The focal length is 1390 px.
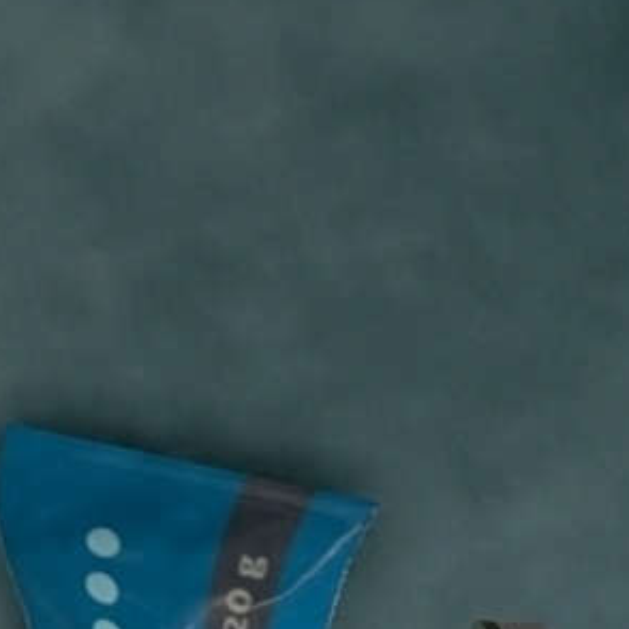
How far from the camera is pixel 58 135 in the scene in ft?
0.737

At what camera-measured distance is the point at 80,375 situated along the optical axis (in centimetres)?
22.9

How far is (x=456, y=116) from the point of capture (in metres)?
0.228

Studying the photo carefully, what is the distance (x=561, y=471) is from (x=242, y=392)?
5.5 centimetres

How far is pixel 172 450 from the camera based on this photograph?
0.231 m

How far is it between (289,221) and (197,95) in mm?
25

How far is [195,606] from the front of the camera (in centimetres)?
21.8

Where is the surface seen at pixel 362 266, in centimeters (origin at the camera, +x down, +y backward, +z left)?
(-0.8, -23.0, -0.8)

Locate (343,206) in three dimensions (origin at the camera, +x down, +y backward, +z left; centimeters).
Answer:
(-1.7, -22.9, -0.5)

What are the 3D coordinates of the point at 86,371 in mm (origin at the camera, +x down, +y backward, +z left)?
(9, -229, 38)

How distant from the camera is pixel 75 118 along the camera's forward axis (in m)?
0.225

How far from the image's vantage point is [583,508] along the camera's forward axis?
0.237 meters

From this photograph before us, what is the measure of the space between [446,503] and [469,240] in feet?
0.145

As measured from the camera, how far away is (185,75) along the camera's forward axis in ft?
0.738

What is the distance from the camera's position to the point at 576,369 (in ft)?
0.768

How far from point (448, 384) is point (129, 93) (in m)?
0.071

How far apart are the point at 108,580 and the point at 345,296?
6.1 centimetres
